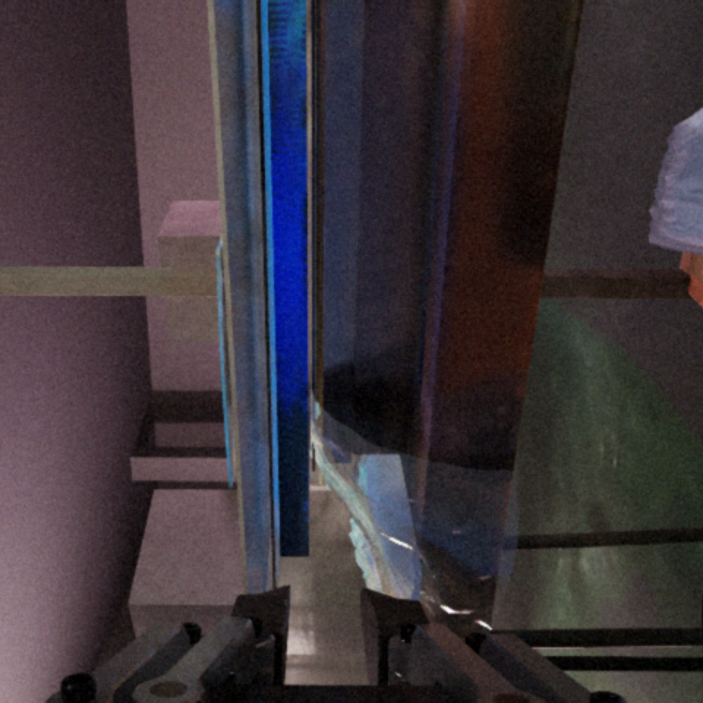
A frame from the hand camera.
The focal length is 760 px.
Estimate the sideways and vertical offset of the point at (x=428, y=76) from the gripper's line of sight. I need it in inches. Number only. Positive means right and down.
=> +1.8, -7.5
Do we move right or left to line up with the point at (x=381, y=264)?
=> right
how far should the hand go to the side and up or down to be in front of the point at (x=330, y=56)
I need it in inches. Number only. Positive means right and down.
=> +0.1, -7.8
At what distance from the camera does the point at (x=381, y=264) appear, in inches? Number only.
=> 14.2
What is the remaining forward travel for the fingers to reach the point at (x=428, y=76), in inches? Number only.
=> 3.7
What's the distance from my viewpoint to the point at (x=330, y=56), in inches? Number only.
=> 12.5
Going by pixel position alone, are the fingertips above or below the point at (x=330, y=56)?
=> below
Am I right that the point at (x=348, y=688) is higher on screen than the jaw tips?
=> no
